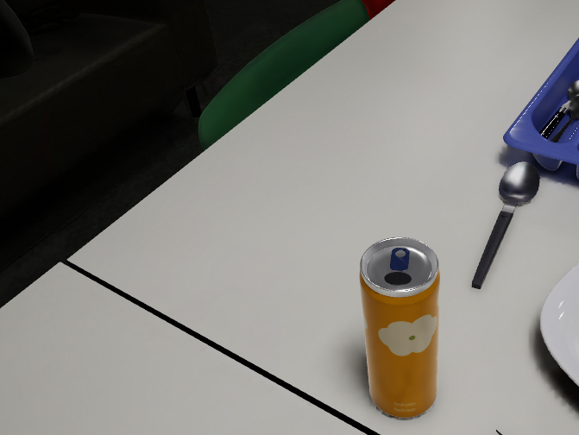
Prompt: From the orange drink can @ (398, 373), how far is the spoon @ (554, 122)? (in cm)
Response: 45.7 cm

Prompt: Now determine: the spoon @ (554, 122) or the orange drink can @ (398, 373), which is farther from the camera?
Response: the spoon

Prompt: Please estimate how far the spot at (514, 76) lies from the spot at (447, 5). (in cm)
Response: 25.6 cm

